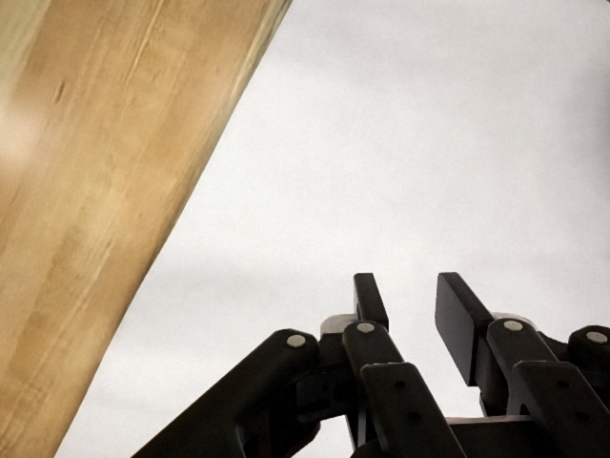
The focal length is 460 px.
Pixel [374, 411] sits 3.4 inches from the camera.
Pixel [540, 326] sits 10.8 inches from the camera.
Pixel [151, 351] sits 9.8 inches from the camera.
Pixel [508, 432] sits 3.5 inches from the camera.
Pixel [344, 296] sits 10.3 inches from the camera.
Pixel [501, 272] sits 10.6 inches from the camera.
